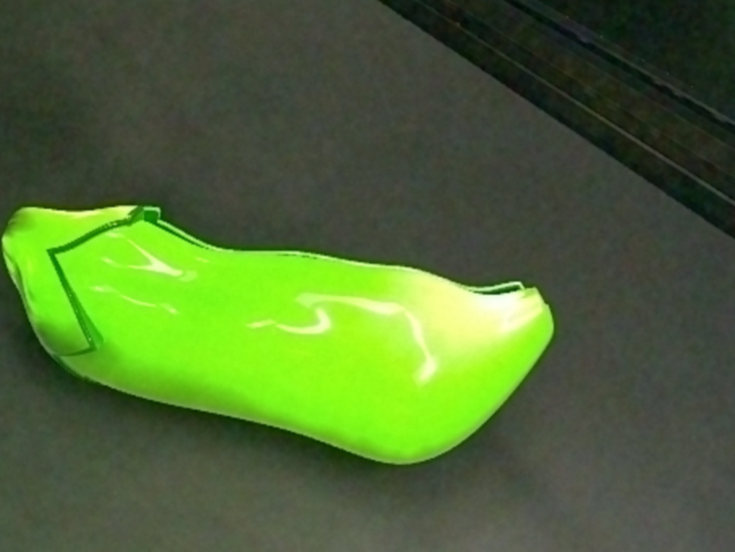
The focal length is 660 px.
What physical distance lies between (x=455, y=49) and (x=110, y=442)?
0.591ft

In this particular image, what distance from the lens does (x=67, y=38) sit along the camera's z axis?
0.633 feet

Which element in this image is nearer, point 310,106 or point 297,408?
point 297,408

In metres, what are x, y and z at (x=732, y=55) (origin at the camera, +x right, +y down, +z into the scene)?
(0.102, -0.062, 0.187)

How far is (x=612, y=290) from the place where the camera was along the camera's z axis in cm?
15.8

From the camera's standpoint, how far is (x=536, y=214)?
6.81 inches

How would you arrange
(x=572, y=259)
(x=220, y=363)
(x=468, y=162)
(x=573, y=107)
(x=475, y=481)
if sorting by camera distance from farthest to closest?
1. (x=573, y=107)
2. (x=468, y=162)
3. (x=572, y=259)
4. (x=475, y=481)
5. (x=220, y=363)

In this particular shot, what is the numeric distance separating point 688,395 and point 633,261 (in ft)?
0.125

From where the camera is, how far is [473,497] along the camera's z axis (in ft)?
0.385

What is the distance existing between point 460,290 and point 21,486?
0.248ft

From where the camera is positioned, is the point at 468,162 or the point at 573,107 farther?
the point at 573,107

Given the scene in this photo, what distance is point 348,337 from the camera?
98 millimetres

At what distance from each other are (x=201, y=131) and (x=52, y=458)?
0.094 metres

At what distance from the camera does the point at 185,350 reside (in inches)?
3.84

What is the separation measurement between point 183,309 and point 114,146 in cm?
8.3

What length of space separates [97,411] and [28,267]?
3.0 centimetres

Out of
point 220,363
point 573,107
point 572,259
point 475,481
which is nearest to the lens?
point 220,363

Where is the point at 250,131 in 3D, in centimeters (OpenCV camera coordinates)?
(-3.2, -3.9, 17.7)

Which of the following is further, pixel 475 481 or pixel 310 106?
pixel 310 106

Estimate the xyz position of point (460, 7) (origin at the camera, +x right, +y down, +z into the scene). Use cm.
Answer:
(3.2, -9.2, 22.3)

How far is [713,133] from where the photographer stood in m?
0.179

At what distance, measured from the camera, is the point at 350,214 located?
0.528ft

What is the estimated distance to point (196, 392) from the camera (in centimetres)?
10.0
